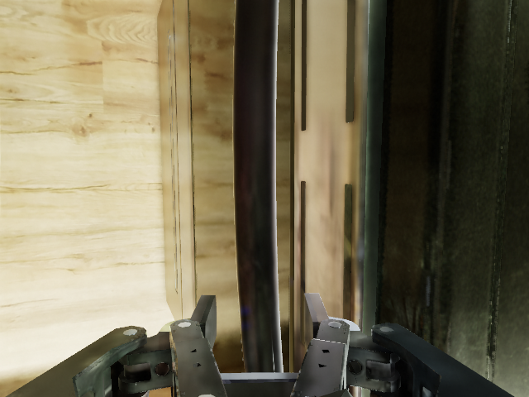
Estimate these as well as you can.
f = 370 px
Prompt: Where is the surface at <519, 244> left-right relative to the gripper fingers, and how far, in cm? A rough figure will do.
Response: 14 centimetres to the right

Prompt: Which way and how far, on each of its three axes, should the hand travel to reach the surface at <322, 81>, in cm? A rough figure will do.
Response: 4 centimetres to the right, 13 centimetres up, 7 centimetres forward

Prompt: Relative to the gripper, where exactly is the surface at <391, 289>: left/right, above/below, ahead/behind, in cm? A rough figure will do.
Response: 7 centimetres to the right, 1 centimetre up, 1 centimetre forward

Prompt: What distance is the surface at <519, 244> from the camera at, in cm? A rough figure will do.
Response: 21 centimetres

